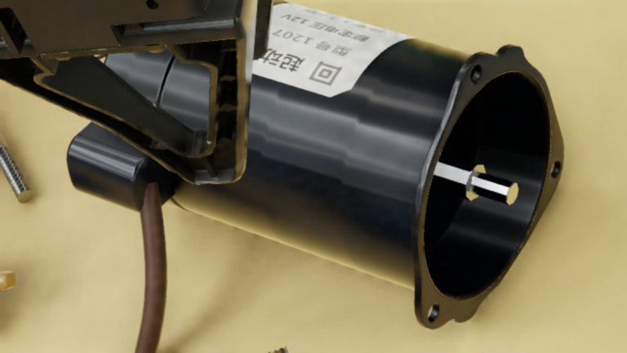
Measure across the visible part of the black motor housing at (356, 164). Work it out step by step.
Actual span ≈ 13.1 cm
Edges: (75, 188), (563, 147)
Apparent span = √((563 - 75)² + (188 - 147)²) = 490 px
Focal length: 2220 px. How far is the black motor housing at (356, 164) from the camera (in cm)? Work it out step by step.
Distance from the camera = focal length · actual span / apparent span = 2220 · 13.1 / 490 = 59.4 cm
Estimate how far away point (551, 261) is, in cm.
59.0
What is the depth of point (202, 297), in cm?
61.4
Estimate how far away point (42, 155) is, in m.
0.67
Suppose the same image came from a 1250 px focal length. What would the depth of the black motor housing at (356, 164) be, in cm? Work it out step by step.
Distance from the camera = focal length · actual span / apparent span = 1250 · 13.1 / 490 = 33.4 cm
